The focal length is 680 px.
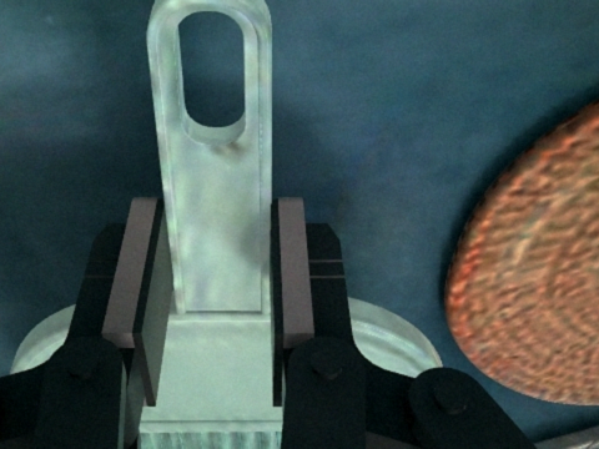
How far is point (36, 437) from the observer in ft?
0.313

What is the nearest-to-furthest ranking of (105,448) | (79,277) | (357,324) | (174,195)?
(105,448) → (174,195) → (357,324) → (79,277)

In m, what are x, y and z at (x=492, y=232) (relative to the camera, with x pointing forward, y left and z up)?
(0.212, -0.059, -0.002)

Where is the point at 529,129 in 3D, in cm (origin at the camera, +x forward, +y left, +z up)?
(19.6, -6.5, 2.7)

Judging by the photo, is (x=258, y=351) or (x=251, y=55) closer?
(x=251, y=55)

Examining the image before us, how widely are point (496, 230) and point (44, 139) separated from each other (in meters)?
0.137

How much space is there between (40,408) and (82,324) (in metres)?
0.020

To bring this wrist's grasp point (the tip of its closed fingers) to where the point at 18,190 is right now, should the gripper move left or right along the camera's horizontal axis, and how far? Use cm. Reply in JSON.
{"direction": "left", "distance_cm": 6.9}

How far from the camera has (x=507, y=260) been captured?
0.725ft

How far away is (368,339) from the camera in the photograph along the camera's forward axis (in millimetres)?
167

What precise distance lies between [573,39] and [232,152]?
10.2 centimetres

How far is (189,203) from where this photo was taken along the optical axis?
0.135 m

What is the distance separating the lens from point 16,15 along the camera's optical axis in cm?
16.4

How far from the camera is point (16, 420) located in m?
0.102

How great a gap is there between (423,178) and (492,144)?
0.071ft

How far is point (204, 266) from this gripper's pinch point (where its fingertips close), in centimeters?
0.9

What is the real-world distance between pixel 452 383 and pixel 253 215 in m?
0.054

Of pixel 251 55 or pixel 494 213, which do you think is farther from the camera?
pixel 494 213

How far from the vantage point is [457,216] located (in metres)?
0.217

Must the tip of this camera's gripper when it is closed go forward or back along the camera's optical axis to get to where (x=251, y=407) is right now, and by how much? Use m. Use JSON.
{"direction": "forward", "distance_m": 0.045}

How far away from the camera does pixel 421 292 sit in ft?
0.792

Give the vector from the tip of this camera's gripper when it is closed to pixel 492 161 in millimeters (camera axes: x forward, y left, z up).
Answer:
(62, -73, 24)

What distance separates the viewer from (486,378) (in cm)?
28.0

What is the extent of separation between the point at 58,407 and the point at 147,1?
104 millimetres

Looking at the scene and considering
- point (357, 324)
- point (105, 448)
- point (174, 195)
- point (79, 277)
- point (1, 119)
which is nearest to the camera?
point (105, 448)

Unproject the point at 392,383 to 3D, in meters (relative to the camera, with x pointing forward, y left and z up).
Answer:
(0.111, -0.015, -0.026)

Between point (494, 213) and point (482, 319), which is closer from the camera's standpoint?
point (494, 213)
